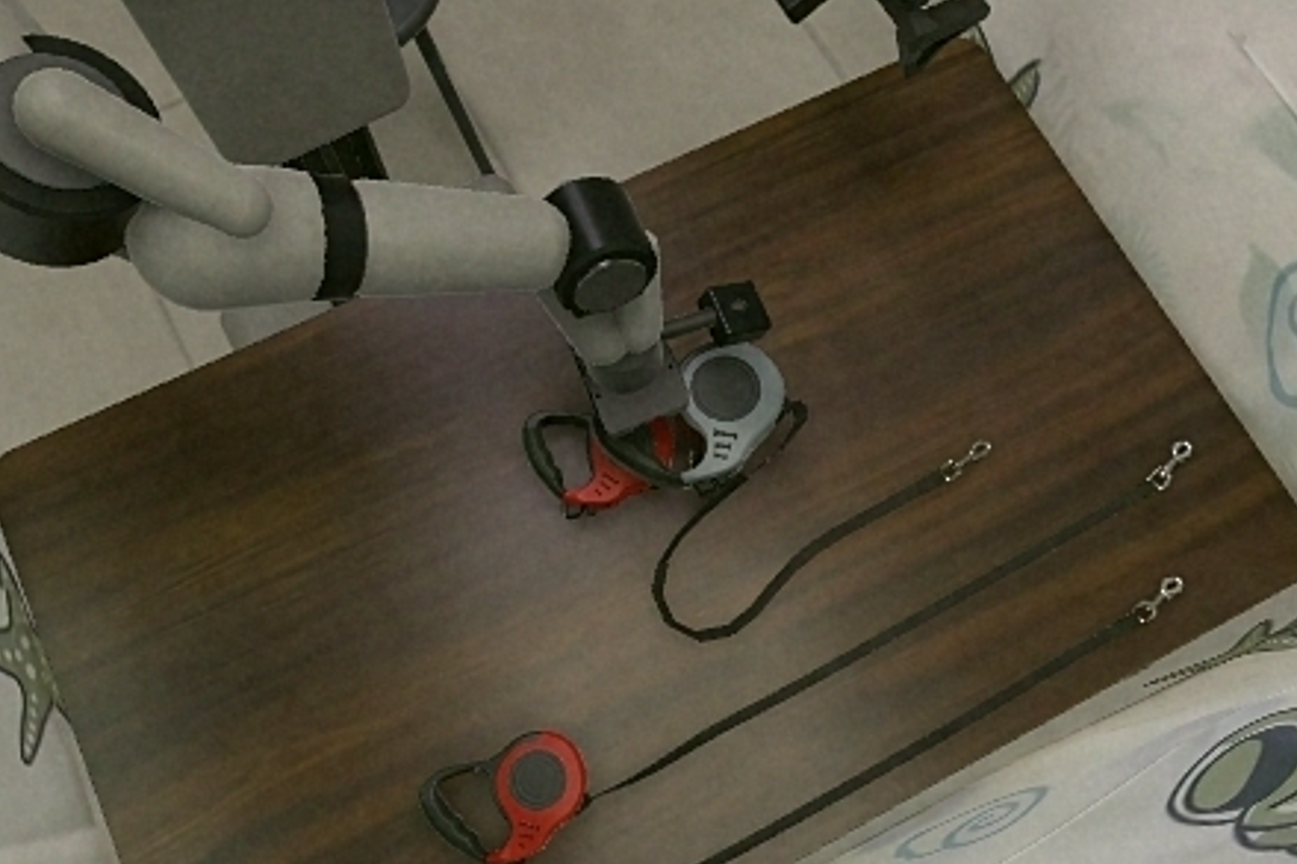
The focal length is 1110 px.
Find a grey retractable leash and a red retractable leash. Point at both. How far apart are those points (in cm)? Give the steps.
Grey retractable leash: at (744, 405), depth ≈ 87.7 cm
Red retractable leash: at (520, 782), depth ≈ 85.2 cm
Offset across the image ≈ 33.8 cm
Depth offset = 87.7 - 85.2 = 2.5 cm
Distance = √(offset across the image² + depth offset²) = √(33.8² + 2.5²) = 33.9 cm
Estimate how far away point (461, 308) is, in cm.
100.1
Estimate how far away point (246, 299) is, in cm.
54.1
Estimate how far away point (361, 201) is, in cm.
56.0
